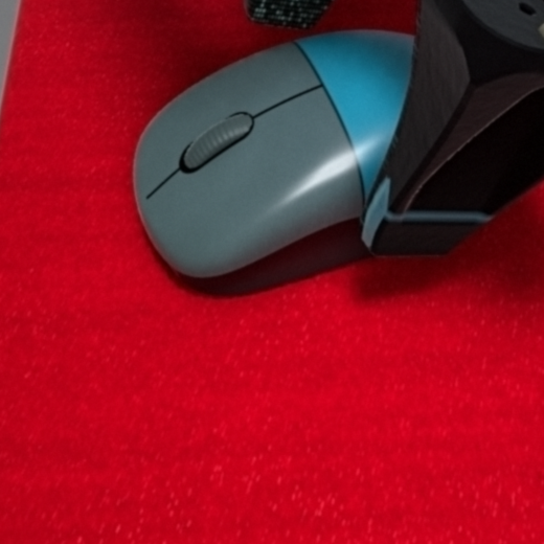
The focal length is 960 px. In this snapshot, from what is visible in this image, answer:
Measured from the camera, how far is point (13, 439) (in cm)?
21.7

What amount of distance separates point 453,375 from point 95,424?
84 millimetres

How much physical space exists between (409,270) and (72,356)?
0.086m

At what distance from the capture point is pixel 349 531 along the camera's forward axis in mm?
201

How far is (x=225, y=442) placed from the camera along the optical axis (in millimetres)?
215

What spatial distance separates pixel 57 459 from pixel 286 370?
2.18 inches

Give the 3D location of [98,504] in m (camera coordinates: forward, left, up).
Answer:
(0.207, 0.037, -0.050)

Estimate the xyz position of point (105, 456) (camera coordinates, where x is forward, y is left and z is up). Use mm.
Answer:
(214, 37, -41)

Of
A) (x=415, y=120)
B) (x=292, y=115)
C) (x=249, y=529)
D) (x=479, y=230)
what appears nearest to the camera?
(x=415, y=120)

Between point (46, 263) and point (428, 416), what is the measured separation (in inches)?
4.12

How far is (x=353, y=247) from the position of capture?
9.42 inches

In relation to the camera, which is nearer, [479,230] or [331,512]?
[331,512]

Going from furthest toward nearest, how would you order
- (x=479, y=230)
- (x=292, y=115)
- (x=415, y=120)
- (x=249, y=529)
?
(x=479, y=230) > (x=292, y=115) > (x=249, y=529) > (x=415, y=120)

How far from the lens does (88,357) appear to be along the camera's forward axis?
23.0 cm

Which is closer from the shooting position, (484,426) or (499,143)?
(499,143)

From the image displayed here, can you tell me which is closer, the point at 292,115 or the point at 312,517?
the point at 312,517

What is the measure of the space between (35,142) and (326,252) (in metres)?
0.095

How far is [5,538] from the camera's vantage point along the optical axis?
0.666 ft

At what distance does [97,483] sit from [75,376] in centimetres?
2.9

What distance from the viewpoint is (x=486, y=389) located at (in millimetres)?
221

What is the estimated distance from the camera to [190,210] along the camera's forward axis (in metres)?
0.229

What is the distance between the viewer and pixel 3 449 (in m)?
0.216

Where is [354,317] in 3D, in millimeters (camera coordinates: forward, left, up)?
(235, -20, -11)
